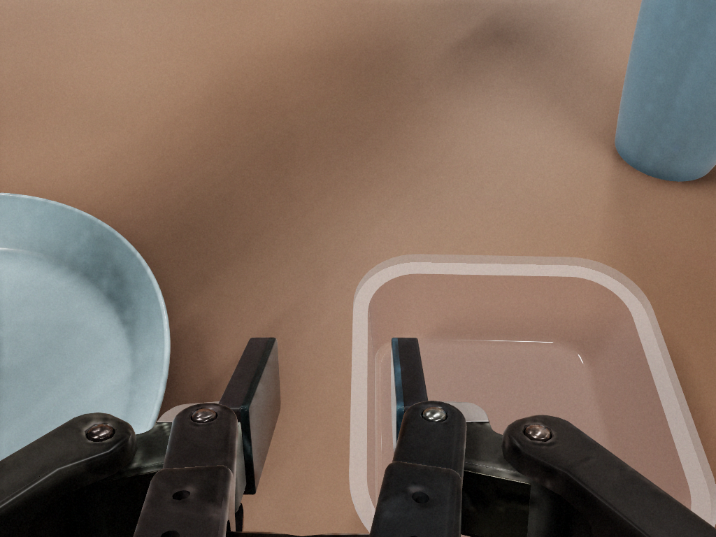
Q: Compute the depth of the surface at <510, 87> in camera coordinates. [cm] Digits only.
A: 37.0
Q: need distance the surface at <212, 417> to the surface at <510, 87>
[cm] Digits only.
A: 30.7
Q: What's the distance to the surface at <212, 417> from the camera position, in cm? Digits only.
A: 11.9
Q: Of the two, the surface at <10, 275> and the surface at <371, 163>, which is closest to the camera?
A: surface at <10, 275>
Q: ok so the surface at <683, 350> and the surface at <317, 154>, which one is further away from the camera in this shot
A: surface at <317, 154>
